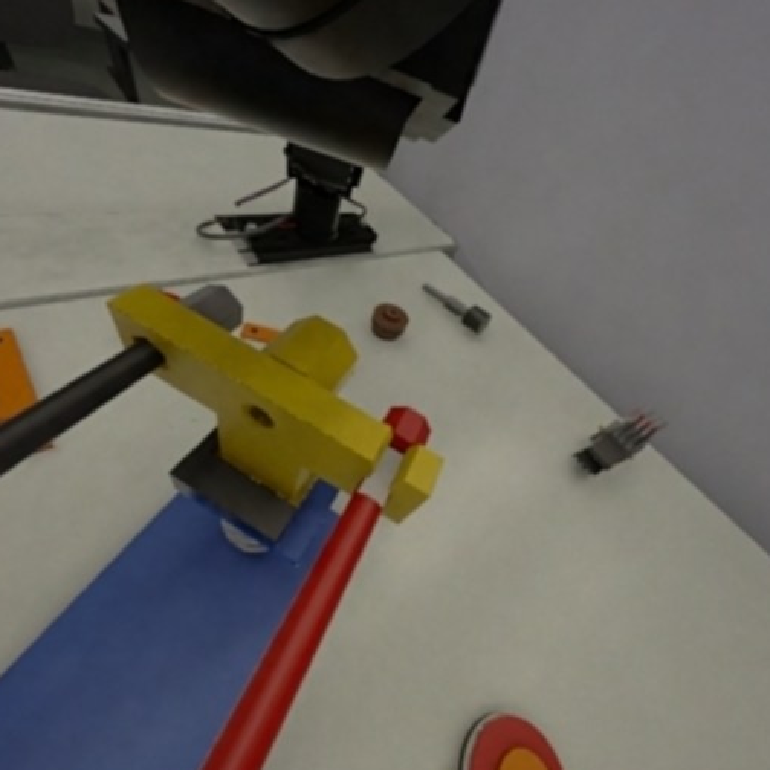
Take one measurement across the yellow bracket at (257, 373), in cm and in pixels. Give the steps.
Real size ≈ 5.9 cm
Endpoints: (212, 412), (323, 318)
Size in pixels = sqrt((323 - 212)^2 + (412 - 318)^2) = 145 px
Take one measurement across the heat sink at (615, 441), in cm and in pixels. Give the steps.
Real size ≈ 8.7 cm
Endpoints: (587, 468), (647, 414)
Size in pixels = sqrt((647 - 587)^2 + (468 - 414)^2) = 81 px
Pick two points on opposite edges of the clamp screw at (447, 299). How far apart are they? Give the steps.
Real size ≈ 11.4 cm
Endpoints: (423, 284), (487, 326)
Size in pixels = sqrt((487 - 423)^2 + (326 - 284)^2) = 77 px
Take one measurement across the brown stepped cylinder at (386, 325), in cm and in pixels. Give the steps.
Real size ≈ 4.6 cm
Endpoints: (380, 339), (396, 305)
Size in pixels = sqrt((396 - 380)^2 + (339 - 305)^2) = 38 px
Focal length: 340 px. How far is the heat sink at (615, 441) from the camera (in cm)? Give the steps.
Distance = focal length * real size / size in pixels = 340 * 8.7 / 81 = 36.5 cm
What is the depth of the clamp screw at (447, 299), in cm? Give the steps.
Distance = focal length * real size / size in pixels = 340 * 11.4 / 77 = 50.3 cm
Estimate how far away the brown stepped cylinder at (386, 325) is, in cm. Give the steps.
Distance = focal length * real size / size in pixels = 340 * 4.6 / 38 = 41.2 cm
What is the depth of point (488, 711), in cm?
22.1
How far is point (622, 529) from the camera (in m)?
0.343
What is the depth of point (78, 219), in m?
0.383
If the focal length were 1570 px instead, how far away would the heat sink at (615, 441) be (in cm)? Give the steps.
Distance = focal length * real size / size in pixels = 1570 * 8.7 / 81 = 168.6 cm
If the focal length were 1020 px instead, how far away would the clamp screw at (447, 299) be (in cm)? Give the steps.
Distance = focal length * real size / size in pixels = 1020 * 11.4 / 77 = 151.0 cm
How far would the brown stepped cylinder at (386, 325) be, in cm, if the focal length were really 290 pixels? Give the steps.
Distance = focal length * real size / size in pixels = 290 * 4.6 / 38 = 35.1 cm
